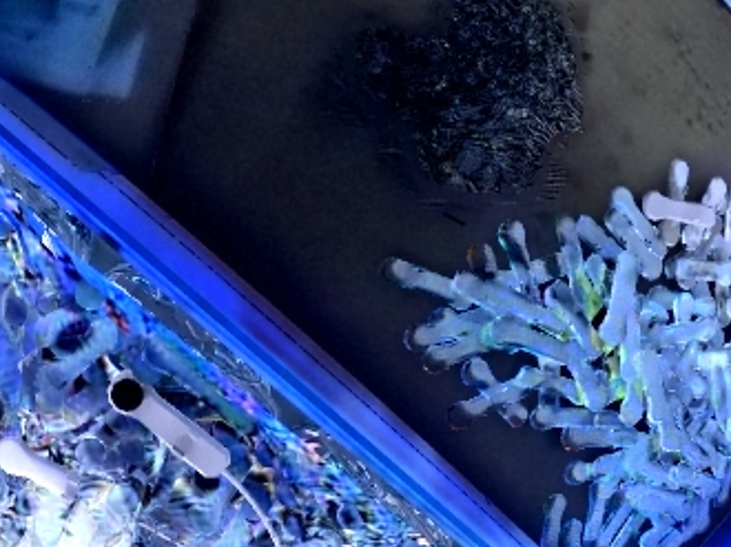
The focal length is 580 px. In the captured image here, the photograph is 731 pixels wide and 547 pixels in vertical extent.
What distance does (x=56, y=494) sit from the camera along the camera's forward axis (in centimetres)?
14.8

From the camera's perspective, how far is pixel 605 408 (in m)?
0.254

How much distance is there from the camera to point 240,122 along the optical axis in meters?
0.215

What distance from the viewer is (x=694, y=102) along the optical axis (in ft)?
0.790

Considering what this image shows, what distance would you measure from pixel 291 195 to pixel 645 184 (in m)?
0.157

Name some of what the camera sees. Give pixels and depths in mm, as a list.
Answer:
- white cable [145, 399]: 146 mm

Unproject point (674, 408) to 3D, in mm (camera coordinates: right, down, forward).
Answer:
(149, 57, 244)

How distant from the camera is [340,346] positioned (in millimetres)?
232

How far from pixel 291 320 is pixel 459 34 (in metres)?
0.135

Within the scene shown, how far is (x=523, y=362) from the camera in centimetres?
24.5

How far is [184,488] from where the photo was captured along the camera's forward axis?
0.162 metres

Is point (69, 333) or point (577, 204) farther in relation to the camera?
point (577, 204)

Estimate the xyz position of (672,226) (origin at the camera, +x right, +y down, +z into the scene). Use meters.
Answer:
(0.140, -0.025, 0.240)

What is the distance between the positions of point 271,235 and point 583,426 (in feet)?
0.536

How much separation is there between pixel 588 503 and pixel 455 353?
0.373 ft

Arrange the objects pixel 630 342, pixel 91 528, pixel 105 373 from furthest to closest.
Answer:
pixel 630 342
pixel 105 373
pixel 91 528

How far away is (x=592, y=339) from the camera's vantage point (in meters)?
0.237
